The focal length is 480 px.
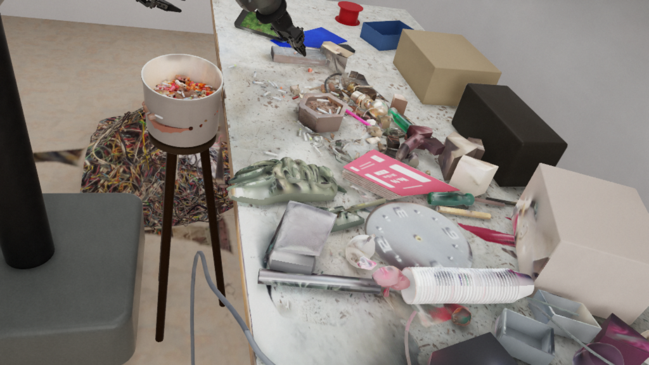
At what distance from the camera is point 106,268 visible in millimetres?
1435

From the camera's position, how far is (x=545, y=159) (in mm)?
1013

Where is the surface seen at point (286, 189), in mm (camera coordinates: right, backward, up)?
(-69, -867, -12)

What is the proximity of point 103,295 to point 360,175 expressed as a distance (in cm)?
88.1

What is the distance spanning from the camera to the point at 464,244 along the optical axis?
2.852 ft

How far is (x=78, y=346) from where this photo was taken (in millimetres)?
1309

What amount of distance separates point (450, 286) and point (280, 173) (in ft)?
1.167

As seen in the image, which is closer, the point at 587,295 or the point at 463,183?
the point at 587,295

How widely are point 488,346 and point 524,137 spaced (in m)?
0.483

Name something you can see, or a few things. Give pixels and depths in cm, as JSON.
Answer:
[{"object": "brown hexagonal container", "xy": [306, 111], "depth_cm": 106.8}, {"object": "cream-white block", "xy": [467, 173], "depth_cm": 97.6}, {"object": "grey block", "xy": [296, 58], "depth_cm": 133.0}, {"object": "carton", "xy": [445, 61], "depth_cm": 126.7}, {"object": "grey metal pipe", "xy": [345, 281], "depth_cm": 72.8}, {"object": "grey open box", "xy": [538, 335], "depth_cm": 73.0}]

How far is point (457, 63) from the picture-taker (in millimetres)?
1272

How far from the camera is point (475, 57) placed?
4.353ft

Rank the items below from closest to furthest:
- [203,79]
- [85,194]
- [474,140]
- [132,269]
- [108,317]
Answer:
[474,140] < [203,79] < [108,317] < [132,269] < [85,194]

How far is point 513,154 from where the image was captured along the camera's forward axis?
0.993 metres

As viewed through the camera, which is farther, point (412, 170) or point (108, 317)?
point (108, 317)

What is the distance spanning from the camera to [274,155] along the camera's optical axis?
98.2cm

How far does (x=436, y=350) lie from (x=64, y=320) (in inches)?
41.68

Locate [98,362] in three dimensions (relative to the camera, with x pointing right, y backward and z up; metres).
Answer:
(-0.645, -1.372, -0.513)
